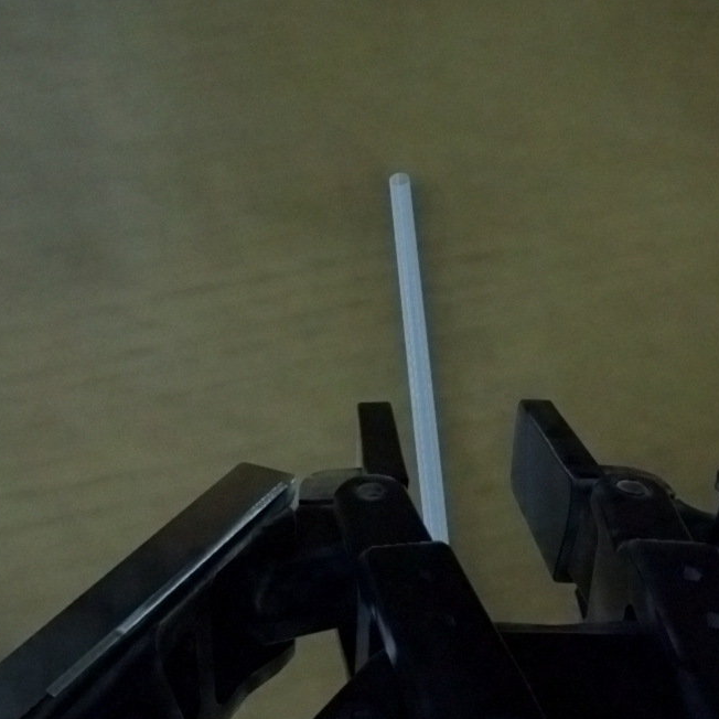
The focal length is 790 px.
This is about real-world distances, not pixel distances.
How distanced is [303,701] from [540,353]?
12.0 cm

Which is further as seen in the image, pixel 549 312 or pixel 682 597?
pixel 549 312

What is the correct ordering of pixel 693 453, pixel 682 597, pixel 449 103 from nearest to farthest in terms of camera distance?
pixel 682 597 → pixel 693 453 → pixel 449 103

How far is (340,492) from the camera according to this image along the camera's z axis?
0.126 meters

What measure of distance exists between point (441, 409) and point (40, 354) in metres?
0.119

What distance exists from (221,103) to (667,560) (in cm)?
22.6

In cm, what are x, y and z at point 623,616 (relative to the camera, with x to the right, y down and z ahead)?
(3.6, 3.5, 10.7)

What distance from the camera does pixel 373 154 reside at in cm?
27.1

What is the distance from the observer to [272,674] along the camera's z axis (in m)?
0.123

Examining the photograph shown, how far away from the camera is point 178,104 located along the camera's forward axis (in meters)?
0.276

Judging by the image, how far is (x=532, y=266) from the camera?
0.834ft

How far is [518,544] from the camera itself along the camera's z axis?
0.702 feet

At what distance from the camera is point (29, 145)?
265mm

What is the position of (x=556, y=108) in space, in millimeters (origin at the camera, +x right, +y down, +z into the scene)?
(68, -86, 284)

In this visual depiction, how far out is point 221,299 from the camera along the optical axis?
0.797ft

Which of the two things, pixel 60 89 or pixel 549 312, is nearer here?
pixel 549 312

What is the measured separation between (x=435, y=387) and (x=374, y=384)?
0.018 meters
